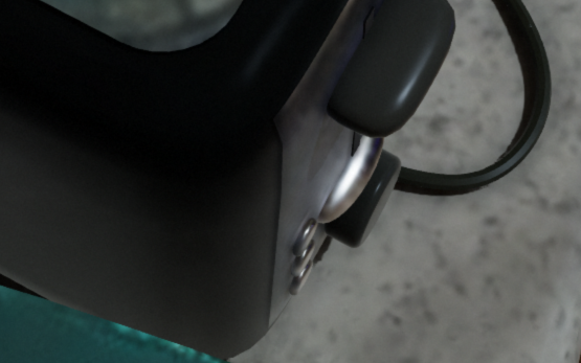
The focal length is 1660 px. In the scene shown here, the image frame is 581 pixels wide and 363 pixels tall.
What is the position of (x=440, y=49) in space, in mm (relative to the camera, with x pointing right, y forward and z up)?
(40, 445, 35)

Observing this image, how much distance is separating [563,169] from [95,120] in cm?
24.7

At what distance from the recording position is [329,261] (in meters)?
0.582

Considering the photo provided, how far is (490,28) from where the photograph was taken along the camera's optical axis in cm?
62.0

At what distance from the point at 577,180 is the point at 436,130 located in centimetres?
5.4

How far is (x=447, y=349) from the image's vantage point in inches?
22.48

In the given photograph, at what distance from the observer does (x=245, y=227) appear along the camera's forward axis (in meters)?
0.445

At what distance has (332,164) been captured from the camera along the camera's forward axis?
0.496 metres

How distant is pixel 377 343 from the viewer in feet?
1.873

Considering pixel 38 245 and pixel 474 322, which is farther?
pixel 474 322

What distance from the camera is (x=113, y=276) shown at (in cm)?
49.4

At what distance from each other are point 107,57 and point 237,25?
32 millimetres

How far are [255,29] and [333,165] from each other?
4.16 inches

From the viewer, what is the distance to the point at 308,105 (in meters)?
0.419

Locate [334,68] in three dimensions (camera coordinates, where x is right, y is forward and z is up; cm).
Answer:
(1.1, 42.7, 2.9)

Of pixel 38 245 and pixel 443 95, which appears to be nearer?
pixel 38 245
